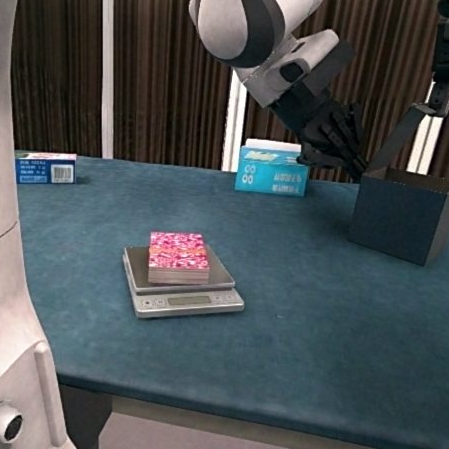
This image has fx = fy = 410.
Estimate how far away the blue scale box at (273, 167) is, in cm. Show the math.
Actual size ≈ 12.9 cm
Edges: (238, 164), (307, 170)
Size in pixels = √((307 − 238)² + (170 − 164)²) = 69 px
Depth = focal length × actual size / size in pixels = 410 × 12.9 / 69 = 76.7 cm
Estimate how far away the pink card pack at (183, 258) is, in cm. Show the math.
Actual size ≈ 5.9 cm
Edges: (149, 257), (206, 259)
Size in pixels = √((206 − 149)² + (259 − 257)²) = 57 px
Depth = focal length × actual size / size in pixels = 410 × 5.9 / 57 = 42.4 cm
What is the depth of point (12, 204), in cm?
19.6
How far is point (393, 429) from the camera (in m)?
0.277
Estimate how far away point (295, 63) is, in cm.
49.6
